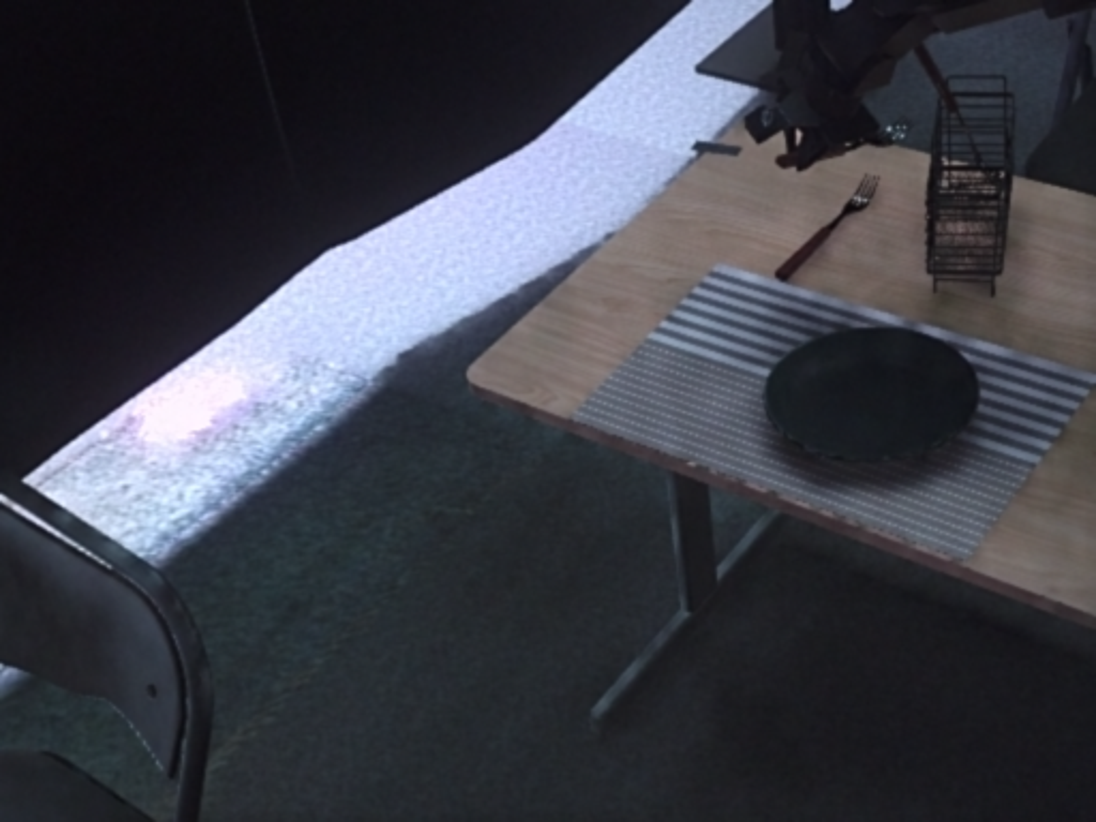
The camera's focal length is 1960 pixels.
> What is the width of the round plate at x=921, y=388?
Something like 0.21 meters.
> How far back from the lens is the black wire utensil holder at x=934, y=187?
Roughly 2.12 meters.
